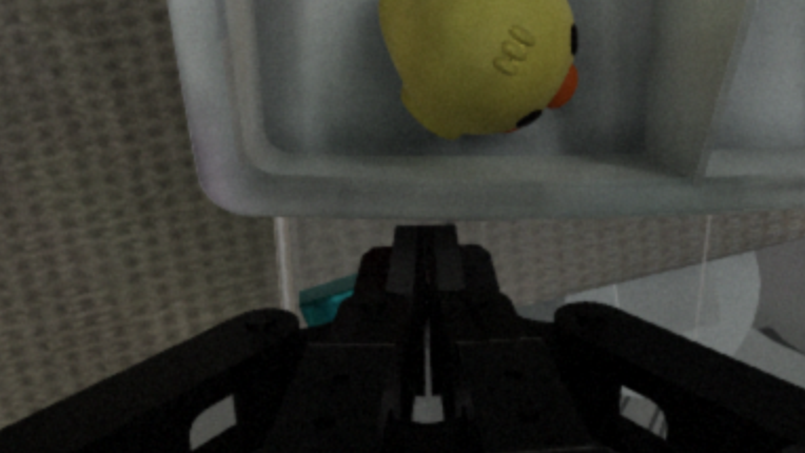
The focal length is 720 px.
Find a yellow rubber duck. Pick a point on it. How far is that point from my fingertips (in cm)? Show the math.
Where the fingertips would meet: at (426, 277), depth ≈ 16.0 cm
Yellow rubber duck: at (494, 74), depth ≈ 11.4 cm
Ahead = object depth - fingertip depth = 11.4 - 16.0 = -4.6 cm
Right of the fingertips ≈ 1.1 cm
Down from the fingertips ≈ -3.5 cm
Total distance = √(ahead² + right² + down²) = √((-4.6)² + 1.1² + (-3.5)²) = 5.9 cm
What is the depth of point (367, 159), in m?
0.144
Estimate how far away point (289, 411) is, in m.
0.085
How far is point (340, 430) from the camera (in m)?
0.081
